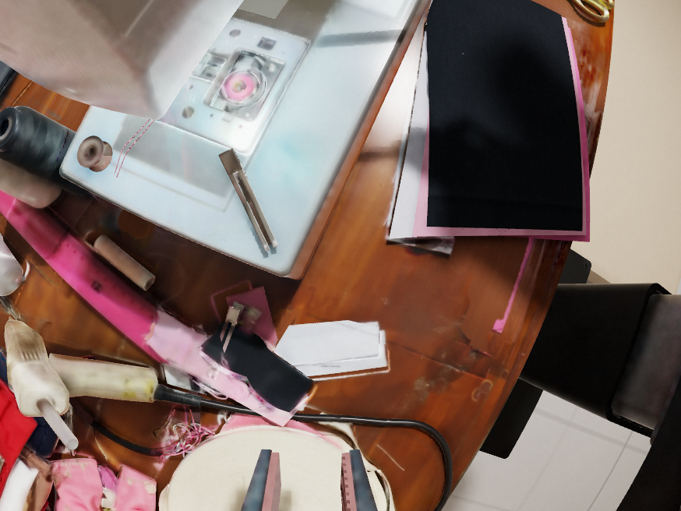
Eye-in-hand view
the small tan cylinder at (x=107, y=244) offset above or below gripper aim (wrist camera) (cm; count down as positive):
-7.1
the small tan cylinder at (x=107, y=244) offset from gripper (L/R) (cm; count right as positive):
-16.5
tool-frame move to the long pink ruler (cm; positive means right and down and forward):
(-18.9, -5.3, 15.6)
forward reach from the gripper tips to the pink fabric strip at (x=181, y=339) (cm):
14.0
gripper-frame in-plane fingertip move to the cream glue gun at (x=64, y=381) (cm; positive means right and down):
(-17.3, 1.4)
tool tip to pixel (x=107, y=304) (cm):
22.6
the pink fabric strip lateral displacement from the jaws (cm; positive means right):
-10.1
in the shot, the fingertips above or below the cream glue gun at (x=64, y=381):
below
